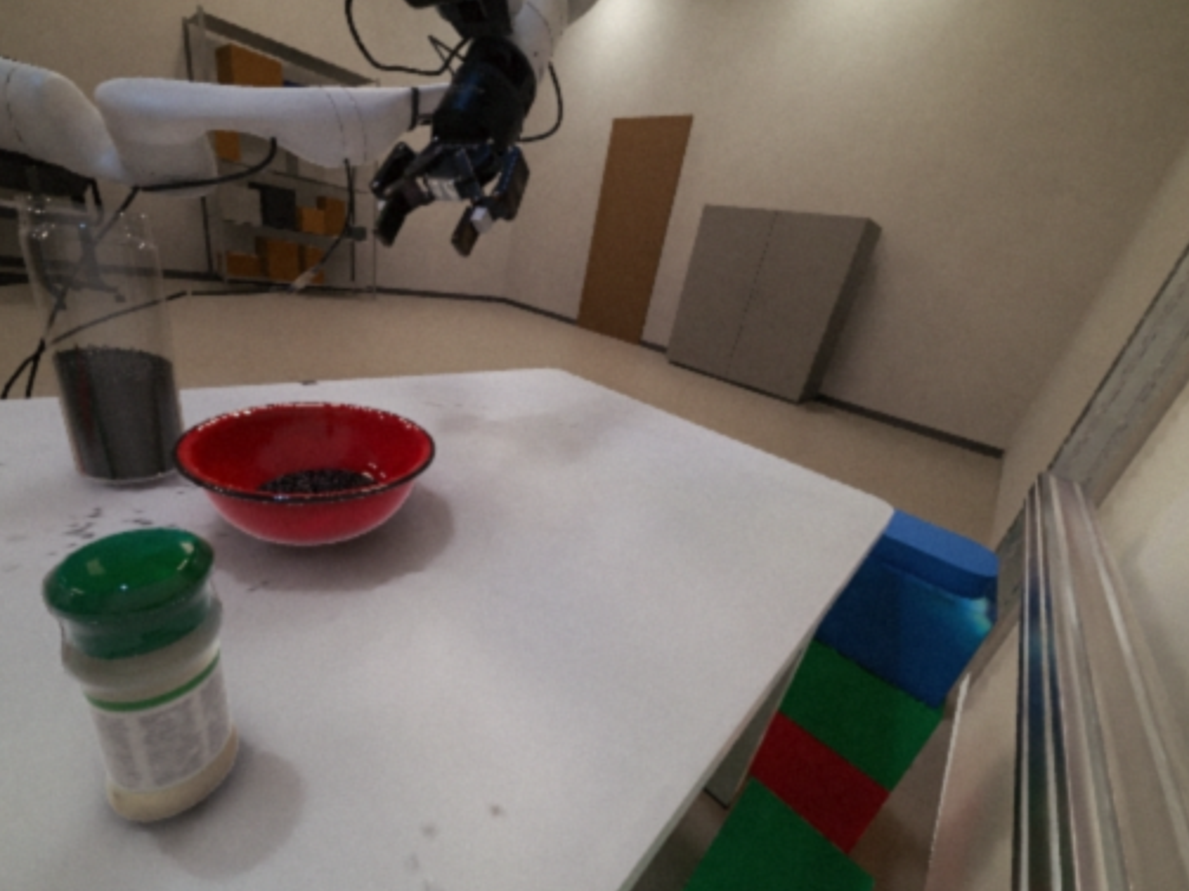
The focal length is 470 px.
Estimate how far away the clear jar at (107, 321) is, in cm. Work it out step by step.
Actual span ~ 18.0 cm
Edges: (78, 203), (146, 479)
Span in the image = sqrt((146 - 78)**2 + (479 - 203)**2) = 284 px
Depth = focal length * actual span / span in the image = 470 * 18.0 / 284 = 29.8 cm
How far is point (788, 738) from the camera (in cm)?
73.9
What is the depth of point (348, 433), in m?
0.39
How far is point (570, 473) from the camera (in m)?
0.49
